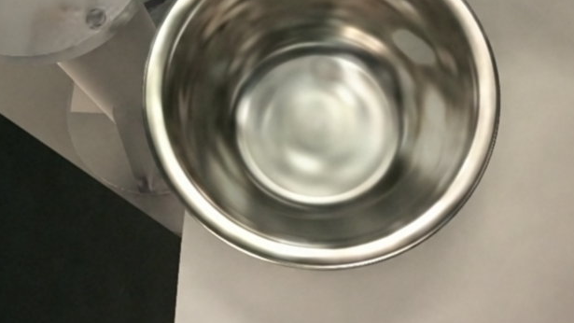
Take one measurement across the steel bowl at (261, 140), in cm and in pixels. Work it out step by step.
Physical size ≈ 13.5 cm
Edges: (141, 100), (500, 100)
Size in the image = 500 - 141 = 359 px
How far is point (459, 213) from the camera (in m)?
0.29
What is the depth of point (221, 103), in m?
0.30
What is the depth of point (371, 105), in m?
0.30
